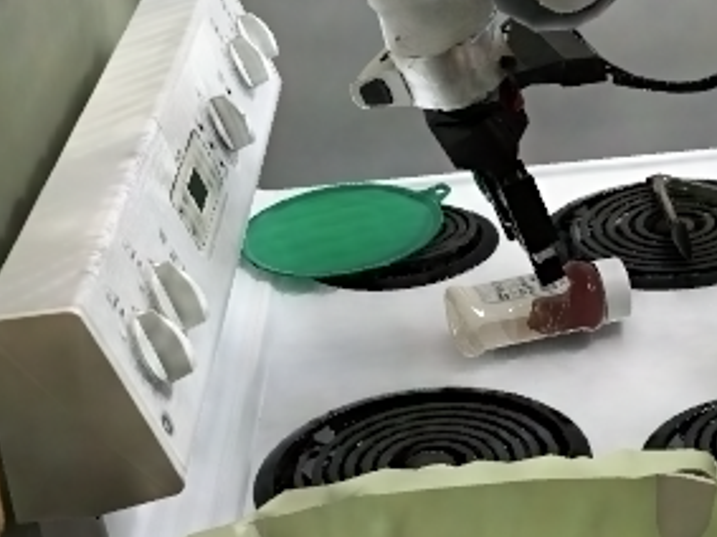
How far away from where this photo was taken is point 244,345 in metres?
1.584

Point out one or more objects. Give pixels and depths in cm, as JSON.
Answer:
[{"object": "tomato ketchup bottle", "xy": [510, 300], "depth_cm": 150.7}, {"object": "green disc", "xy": [279, 246], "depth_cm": 174.1}]

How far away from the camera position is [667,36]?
2046 millimetres

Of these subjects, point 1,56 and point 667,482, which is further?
point 1,56

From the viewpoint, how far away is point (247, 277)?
1.708 meters

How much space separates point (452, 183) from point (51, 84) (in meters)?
0.450

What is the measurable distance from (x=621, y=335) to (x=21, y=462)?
57.0cm

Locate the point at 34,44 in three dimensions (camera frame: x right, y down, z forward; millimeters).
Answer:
(-267, -185, 1548)

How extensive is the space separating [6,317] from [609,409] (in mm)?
506

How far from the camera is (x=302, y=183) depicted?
83.88 inches

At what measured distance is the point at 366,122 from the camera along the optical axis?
2097 millimetres

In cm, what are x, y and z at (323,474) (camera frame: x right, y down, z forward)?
(-2.7, 15.7, 142.7)

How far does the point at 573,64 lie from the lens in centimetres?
139.4

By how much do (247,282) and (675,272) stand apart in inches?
15.19

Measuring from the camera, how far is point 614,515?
0.935 m

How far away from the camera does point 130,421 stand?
1.150 m
